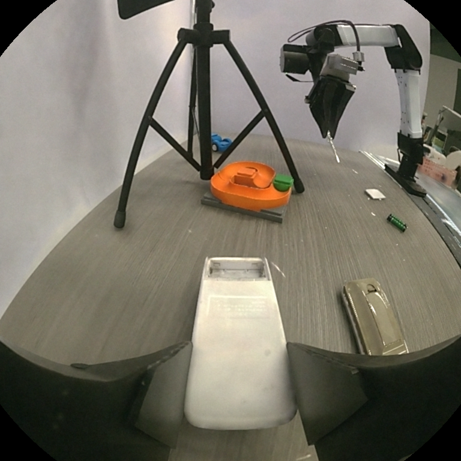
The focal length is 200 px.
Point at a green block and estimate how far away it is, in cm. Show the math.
Location: (278, 180)
Edges: (272, 181), (292, 185)
Size in the image = sqrt((292 - 272)^2 + (185 - 181)^2) = 20 px
Physical size: about 3.2 cm
Depth = focal length * physical size / size in the image = 200 * 3.2 / 20 = 32.0 cm
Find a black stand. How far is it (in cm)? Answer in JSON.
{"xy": [201, 45], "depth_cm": 19.1}
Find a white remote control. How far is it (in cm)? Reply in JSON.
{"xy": [239, 327], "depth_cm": 10.7}
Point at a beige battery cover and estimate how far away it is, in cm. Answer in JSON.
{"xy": [373, 302], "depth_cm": 14.4}
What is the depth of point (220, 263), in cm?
16.9
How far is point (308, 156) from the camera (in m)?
0.525
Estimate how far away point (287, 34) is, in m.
0.470
